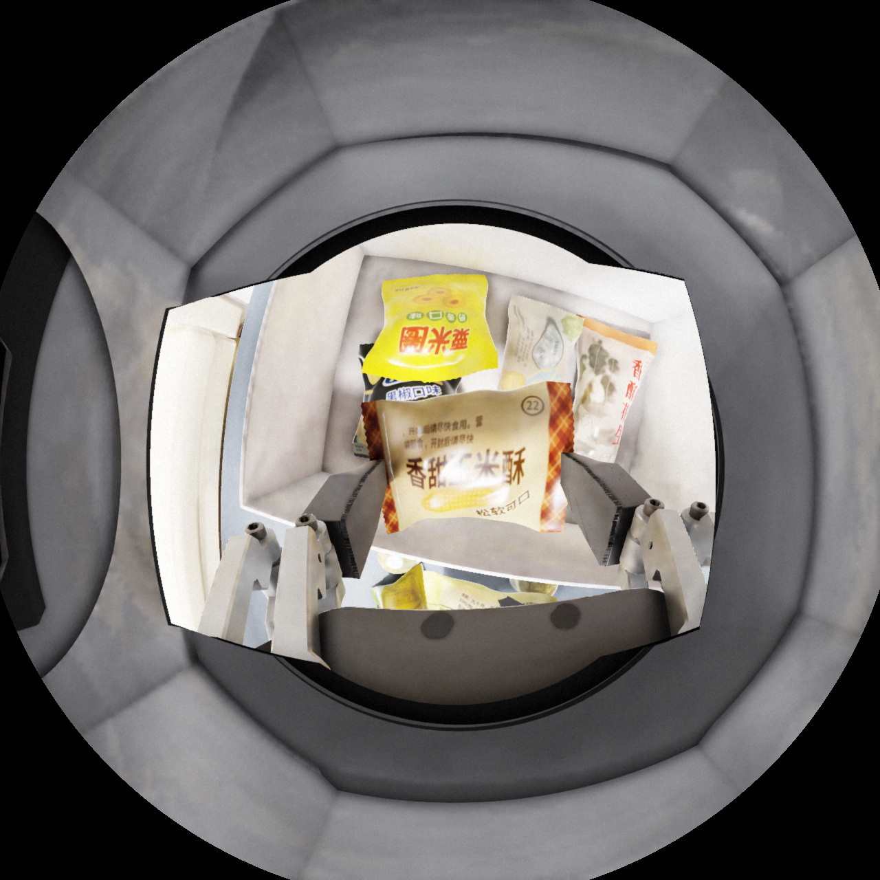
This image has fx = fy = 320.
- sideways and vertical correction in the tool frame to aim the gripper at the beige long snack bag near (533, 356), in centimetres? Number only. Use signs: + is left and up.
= -5.4, 3.2
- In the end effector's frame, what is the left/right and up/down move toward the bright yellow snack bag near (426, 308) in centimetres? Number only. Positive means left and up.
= 2.8, 6.7
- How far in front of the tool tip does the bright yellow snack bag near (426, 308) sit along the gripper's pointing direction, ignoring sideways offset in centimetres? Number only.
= 12.0
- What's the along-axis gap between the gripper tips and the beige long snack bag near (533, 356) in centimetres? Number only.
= 11.7
